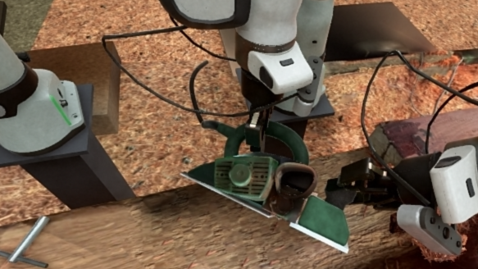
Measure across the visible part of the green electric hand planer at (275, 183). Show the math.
Actual span ≈ 16.0 cm
Edge pixels: (261, 213), (299, 136)
Span in pixels = √((299 − 261)² + (213 − 136)²) = 86 px
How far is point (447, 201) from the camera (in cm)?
30.3
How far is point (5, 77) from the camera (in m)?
0.50
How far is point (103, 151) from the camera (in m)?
0.87
